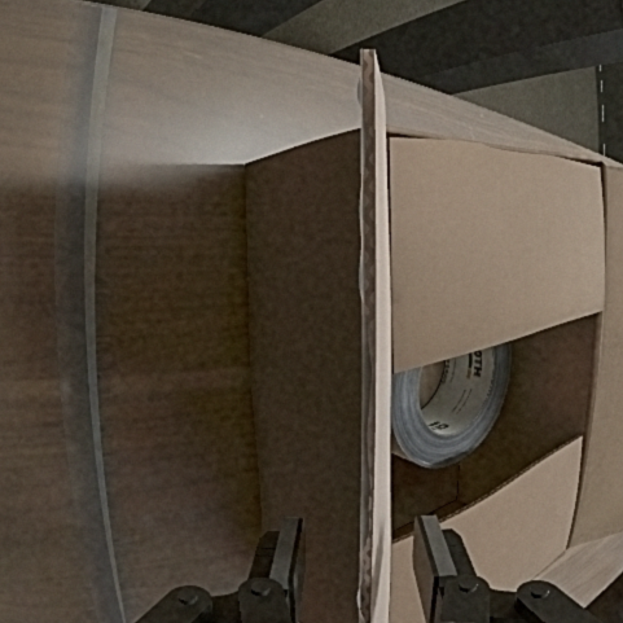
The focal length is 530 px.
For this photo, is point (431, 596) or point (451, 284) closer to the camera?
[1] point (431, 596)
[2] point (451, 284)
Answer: [1] point (431, 596)
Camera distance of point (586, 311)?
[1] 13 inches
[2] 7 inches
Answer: [1] 13 inches
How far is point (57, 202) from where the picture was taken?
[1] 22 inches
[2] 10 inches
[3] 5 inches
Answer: [2] 10 inches
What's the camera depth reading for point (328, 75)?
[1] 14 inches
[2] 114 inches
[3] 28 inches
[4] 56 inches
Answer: [1] 14 inches
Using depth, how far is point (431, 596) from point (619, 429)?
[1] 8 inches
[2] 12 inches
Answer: [2] 12 inches
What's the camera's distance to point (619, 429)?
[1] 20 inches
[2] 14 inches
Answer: [2] 14 inches
